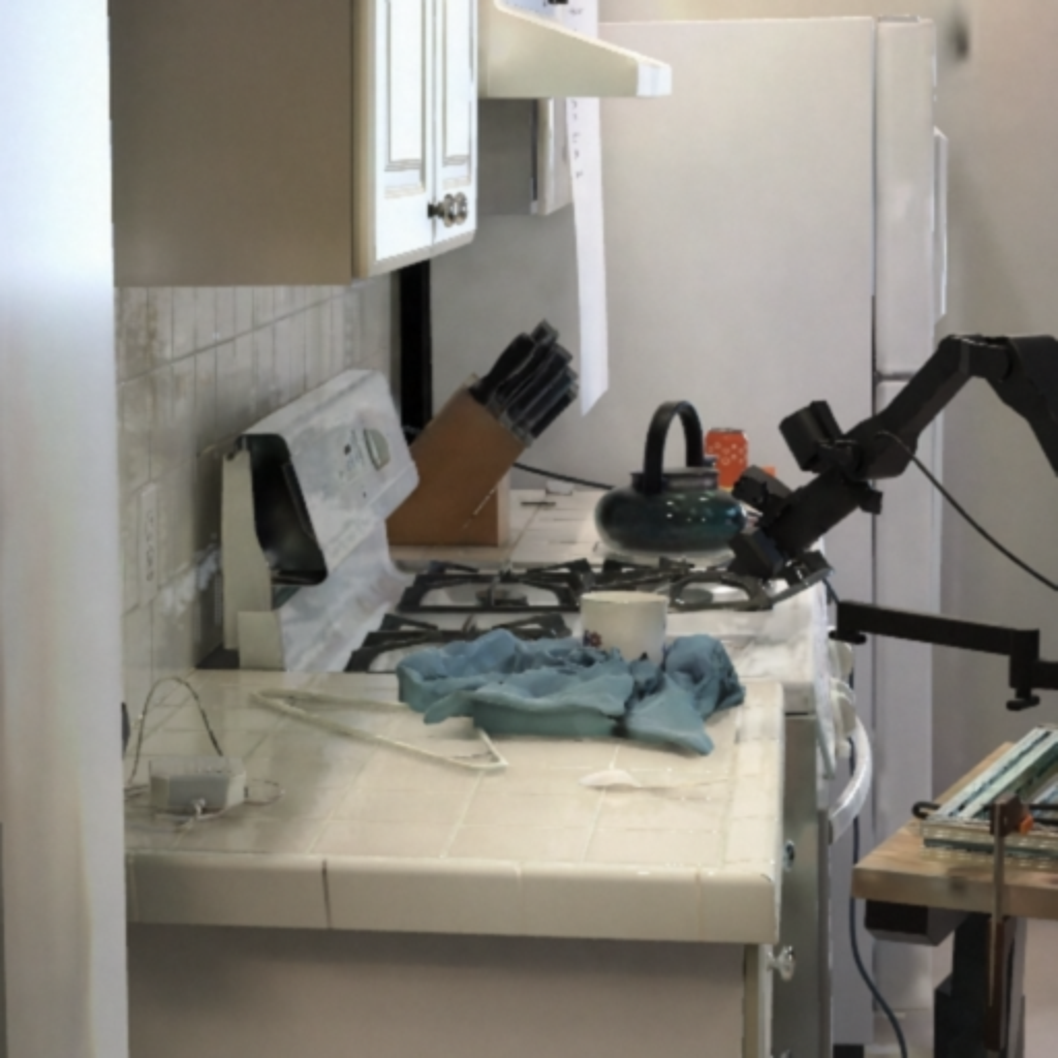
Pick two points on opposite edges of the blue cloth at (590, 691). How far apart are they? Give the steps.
Physical span ≈ 34.4 cm
Edges: (399, 686), (743, 696)
Apparent span = √((743 − 399)² + (696 − 686)²) = 344 px
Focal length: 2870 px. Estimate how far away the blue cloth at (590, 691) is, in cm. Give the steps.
Depth = focal length × physical span ÷ apparent span = 2870 × 34.4 ÷ 344 = 287.0 cm
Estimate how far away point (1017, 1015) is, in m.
2.925
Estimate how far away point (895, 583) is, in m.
4.473
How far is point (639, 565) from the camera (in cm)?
362.2
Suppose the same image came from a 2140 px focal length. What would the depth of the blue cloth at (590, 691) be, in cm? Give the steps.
Depth = focal length × physical span ÷ apparent span = 2140 × 34.4 ÷ 344 = 214.0 cm
